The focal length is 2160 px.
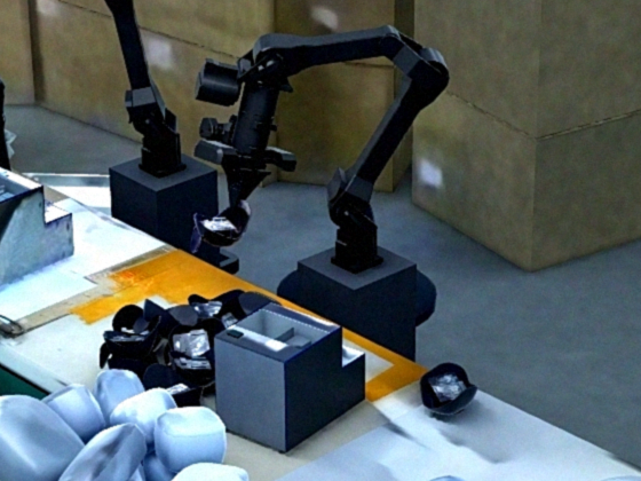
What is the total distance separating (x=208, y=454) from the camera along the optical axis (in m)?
2.858

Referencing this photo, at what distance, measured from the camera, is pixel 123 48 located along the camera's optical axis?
3804 mm

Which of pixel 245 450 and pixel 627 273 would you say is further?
pixel 627 273

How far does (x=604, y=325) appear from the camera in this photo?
4.977 metres

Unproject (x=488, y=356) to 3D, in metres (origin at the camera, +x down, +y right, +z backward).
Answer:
(0.261, 0.377, -4.849)

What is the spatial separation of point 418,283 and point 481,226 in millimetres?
1202

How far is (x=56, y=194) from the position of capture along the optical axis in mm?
3827

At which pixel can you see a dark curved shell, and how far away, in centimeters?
(215, 241), 340.6 centimeters

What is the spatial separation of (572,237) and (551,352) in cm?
47.7

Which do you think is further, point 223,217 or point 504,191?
point 504,191

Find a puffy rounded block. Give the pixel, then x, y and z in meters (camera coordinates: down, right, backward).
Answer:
[207, 439], at (0.262, -0.149, -2.851)

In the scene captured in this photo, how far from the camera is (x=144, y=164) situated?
12.794ft

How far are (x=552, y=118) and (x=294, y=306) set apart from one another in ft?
5.848

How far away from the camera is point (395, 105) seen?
345.8 cm

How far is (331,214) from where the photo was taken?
137.72 inches

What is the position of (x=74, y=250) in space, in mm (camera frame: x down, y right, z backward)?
(16, -411, -3622)

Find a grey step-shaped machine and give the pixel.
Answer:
(10, 215)

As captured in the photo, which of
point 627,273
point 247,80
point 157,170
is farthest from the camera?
point 627,273

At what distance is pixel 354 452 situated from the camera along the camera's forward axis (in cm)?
303.5

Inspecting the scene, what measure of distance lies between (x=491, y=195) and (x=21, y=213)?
6.603 ft
